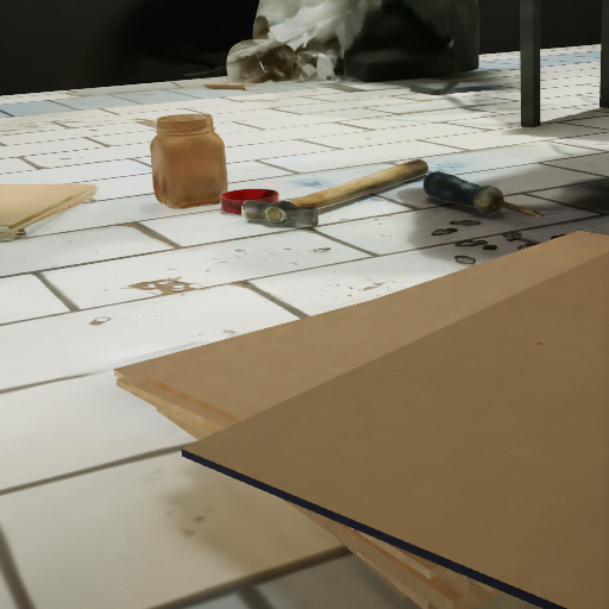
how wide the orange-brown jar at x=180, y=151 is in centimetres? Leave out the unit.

8.3

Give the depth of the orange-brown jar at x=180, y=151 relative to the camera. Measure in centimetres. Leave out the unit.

106.3

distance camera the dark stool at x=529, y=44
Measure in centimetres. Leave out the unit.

151.8

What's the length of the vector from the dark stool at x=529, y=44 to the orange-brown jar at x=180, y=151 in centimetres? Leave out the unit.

69.4

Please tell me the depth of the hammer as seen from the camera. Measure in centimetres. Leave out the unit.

97.7

